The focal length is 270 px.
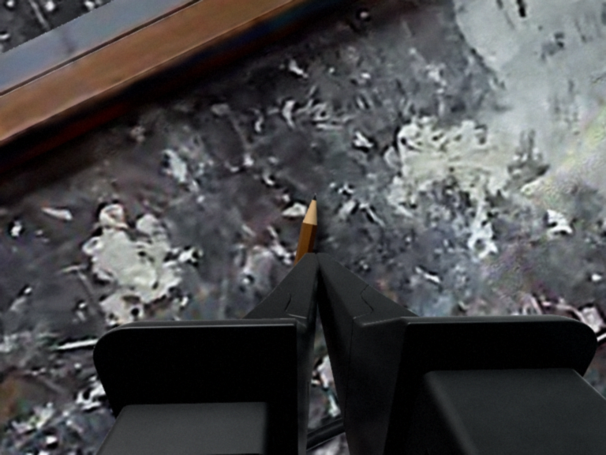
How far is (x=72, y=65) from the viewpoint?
109 millimetres

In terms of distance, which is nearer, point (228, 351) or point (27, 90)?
point (228, 351)

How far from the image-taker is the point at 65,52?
0.108 metres

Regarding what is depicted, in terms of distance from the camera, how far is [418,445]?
0.042 metres

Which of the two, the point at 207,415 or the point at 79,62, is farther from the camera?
the point at 79,62

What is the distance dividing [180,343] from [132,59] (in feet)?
0.396

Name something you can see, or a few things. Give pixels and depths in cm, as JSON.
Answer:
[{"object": "pencil", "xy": [304, 244], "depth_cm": 12.3}]

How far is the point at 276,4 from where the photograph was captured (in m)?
0.110

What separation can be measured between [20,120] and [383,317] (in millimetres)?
152

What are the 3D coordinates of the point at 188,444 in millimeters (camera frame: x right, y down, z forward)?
(-16, 29, 37)

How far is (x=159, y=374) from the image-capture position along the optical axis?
1.57 inches

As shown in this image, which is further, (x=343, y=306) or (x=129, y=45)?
(x=129, y=45)

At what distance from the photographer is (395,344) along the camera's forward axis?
0.041 metres

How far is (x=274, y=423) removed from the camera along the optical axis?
0.041m

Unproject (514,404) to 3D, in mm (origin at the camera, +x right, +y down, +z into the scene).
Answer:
(28, 23, 36)

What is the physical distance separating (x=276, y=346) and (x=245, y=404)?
12 millimetres

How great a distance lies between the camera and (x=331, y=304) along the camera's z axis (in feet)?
0.266
